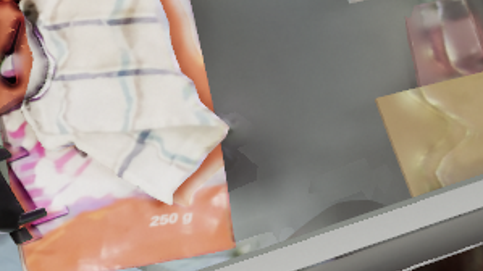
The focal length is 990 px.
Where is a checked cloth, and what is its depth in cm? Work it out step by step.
Position in the image: (117, 60)
Edges: (35, 133), (176, 57)
Size in pixels = sqrt((176 - 35)**2 + (133 - 57)**2) = 160 px
Physical size ~ 16.3 cm
Depth = focal length * physical size / size in pixels = 990 * 16.3 / 160 = 100.9 cm
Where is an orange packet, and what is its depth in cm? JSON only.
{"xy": [96, 241], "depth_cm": 99.3}
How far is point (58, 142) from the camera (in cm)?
100.5
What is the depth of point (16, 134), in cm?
101.6
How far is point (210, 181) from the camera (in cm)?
100.9
